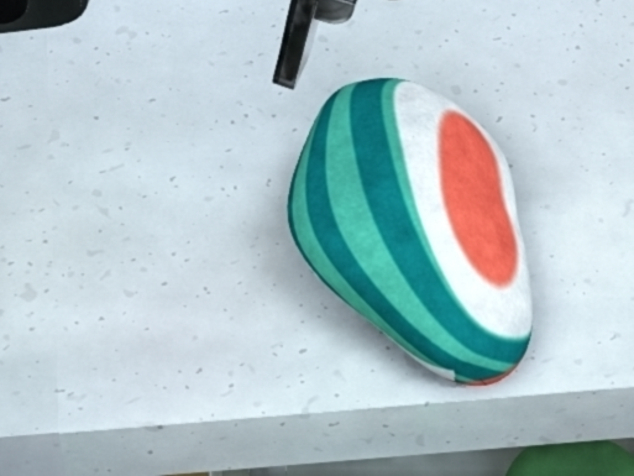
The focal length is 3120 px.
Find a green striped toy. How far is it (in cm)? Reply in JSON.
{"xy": [389, 198], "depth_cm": 104.8}
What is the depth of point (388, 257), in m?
1.037
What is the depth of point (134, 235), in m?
1.102
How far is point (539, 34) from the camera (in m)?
1.162
